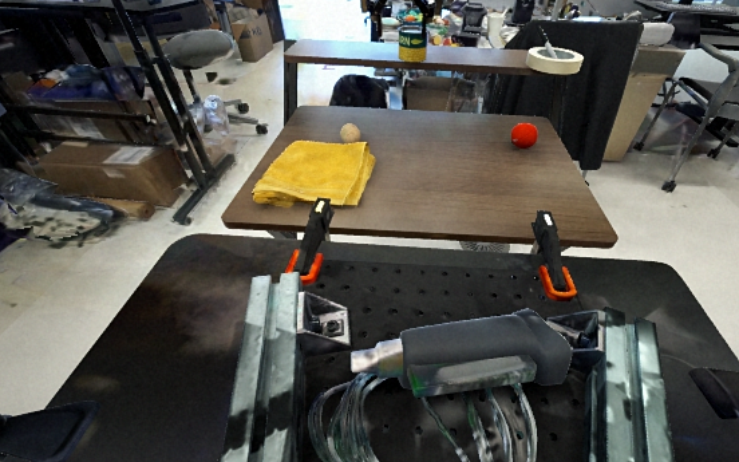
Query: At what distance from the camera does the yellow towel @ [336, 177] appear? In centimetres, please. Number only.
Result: 60.9
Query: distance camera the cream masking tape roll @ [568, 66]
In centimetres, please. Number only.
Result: 62.4
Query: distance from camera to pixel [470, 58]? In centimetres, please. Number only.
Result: 72.4
